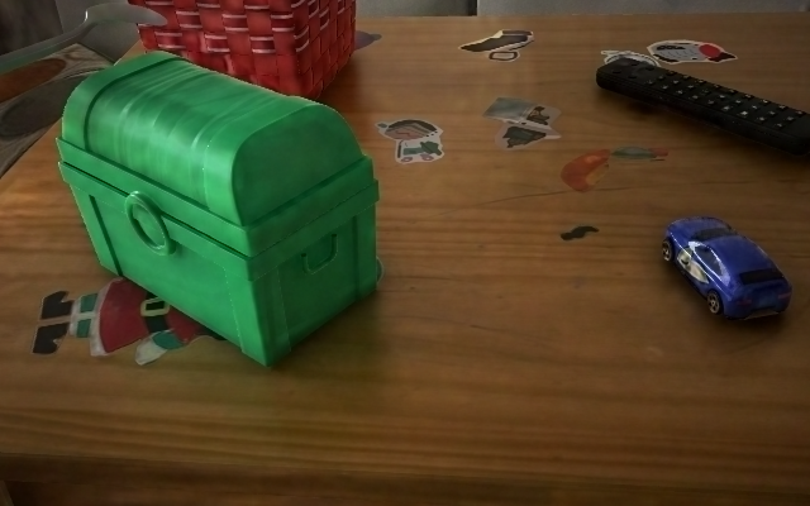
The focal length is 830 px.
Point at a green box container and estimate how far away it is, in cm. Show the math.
Pixel: (180, 209)
Endpoints: (70, 96), (377, 286)
Size in the image = sqrt((377 - 70)**2 + (286 - 96)**2) = 361 px
Physical size ~ 16.2 cm
Depth = focal length * physical size / size in the image = 830 * 16.2 / 361 = 37.2 cm
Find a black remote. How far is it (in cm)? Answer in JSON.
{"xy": [733, 105], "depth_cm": 51.1}
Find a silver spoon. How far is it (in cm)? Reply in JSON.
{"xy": [32, 56], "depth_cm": 40.3}
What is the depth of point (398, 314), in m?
0.38
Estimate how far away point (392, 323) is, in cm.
37.8
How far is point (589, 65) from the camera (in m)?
0.61
